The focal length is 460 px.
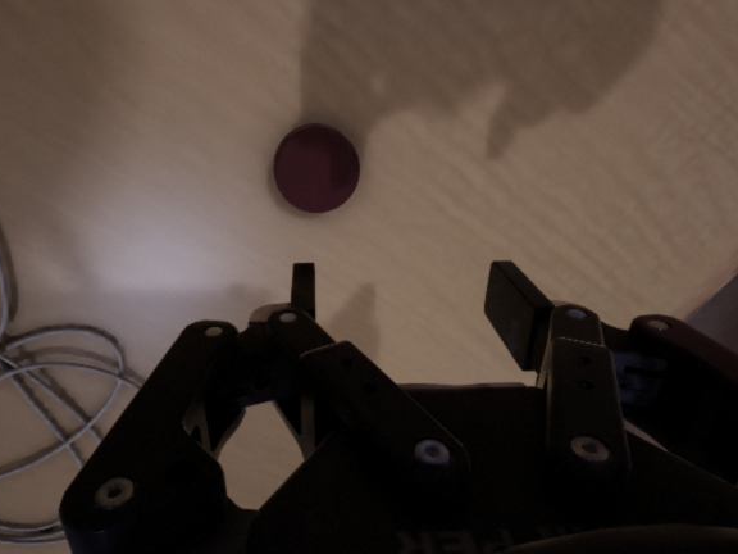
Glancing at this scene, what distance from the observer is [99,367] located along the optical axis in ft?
0.80

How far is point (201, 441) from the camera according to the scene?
96mm

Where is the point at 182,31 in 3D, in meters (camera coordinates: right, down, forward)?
(-0.079, -0.103, 0.187)

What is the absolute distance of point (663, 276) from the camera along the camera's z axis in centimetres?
29.3

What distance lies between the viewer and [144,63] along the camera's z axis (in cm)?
18.8

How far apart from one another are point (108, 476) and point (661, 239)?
302mm

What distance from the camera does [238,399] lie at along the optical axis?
0.378ft

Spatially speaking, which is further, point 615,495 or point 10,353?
point 10,353

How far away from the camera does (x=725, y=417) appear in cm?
10.8

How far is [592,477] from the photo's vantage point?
0.239ft

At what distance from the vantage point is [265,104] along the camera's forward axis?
0.674 feet

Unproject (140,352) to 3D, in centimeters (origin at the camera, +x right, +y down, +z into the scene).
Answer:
(-12.7, 4.2, 24.4)

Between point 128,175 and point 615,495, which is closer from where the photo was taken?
point 615,495

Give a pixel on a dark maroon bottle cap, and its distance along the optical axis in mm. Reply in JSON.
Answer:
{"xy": [324, 155], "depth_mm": 209}

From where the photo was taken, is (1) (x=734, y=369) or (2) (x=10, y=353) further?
(2) (x=10, y=353)

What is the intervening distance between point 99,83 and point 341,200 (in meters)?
0.12

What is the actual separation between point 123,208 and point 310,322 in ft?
0.48

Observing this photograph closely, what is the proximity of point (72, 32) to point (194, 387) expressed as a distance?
0.17 m
